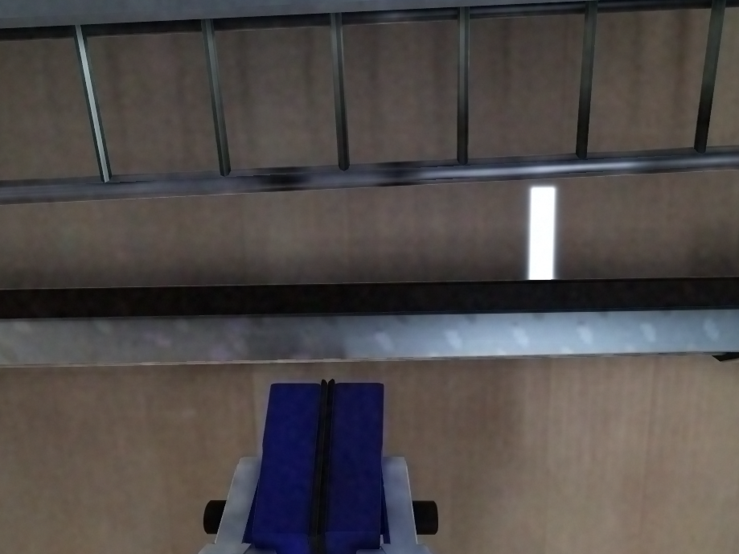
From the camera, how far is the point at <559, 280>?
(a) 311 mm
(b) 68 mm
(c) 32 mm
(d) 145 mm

(d)

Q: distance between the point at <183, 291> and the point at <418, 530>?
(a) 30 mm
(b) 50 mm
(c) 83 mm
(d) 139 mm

(c)

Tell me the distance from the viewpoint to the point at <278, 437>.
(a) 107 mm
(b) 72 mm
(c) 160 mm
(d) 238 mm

(a)

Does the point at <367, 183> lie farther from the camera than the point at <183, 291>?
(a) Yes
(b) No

(b)

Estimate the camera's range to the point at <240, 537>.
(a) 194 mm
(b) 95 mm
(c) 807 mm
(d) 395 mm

(b)

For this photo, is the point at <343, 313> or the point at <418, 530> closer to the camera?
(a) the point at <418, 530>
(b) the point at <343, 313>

(a)

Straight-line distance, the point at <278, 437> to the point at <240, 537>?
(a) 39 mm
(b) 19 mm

(b)

